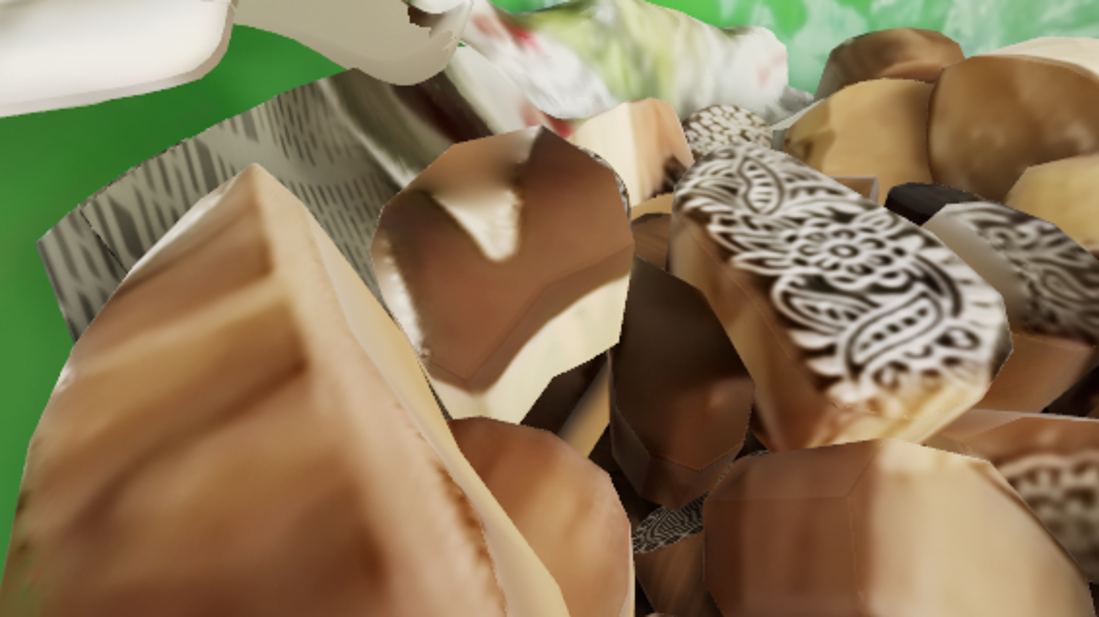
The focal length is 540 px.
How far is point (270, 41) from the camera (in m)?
0.113
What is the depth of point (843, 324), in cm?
9.0
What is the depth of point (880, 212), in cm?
10.6
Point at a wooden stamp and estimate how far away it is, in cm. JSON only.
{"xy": [503, 307], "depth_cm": 7.3}
